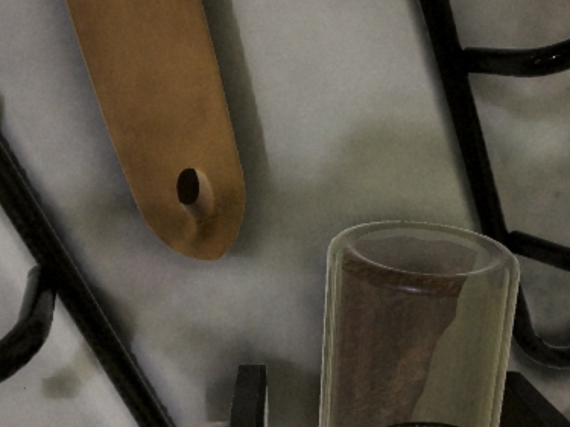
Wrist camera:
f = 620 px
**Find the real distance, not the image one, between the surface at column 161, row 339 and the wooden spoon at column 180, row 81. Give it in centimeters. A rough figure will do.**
6

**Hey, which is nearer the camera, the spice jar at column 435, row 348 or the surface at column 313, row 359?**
spice jar at column 435, row 348

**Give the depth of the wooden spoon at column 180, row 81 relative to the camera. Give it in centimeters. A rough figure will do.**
12

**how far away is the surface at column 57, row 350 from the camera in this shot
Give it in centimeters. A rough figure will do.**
16

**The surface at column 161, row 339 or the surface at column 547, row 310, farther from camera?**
surface at column 547, row 310

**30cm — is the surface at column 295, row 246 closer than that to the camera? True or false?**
true

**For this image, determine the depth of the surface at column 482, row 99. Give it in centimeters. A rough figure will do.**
20

